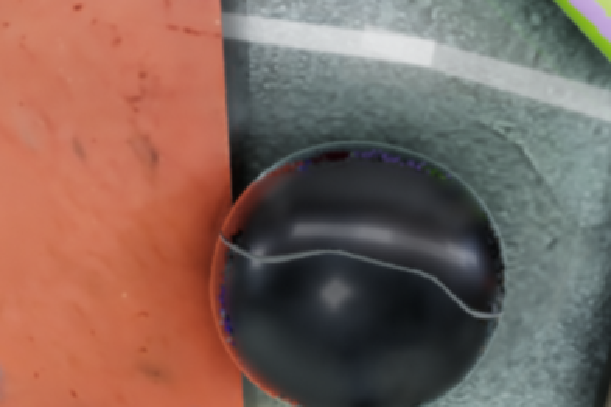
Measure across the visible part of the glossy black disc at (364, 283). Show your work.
Real size ≈ 6.3 cm
Edge pixels: (219, 235), (497, 328)
Size in pixels = √((497 − 219)² + (328 − 235)²) = 293 px
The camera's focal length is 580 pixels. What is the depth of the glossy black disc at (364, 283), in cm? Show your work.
Depth = focal length × real size ÷ size in pixels = 580 × 6.3 ÷ 293 = 12.5 cm
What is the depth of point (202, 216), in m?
0.140
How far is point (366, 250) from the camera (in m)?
0.115
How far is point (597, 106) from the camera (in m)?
0.144
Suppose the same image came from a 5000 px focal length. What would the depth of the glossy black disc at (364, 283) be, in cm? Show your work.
Depth = focal length × real size ÷ size in pixels = 5000 × 6.3 ÷ 293 = 107.5 cm
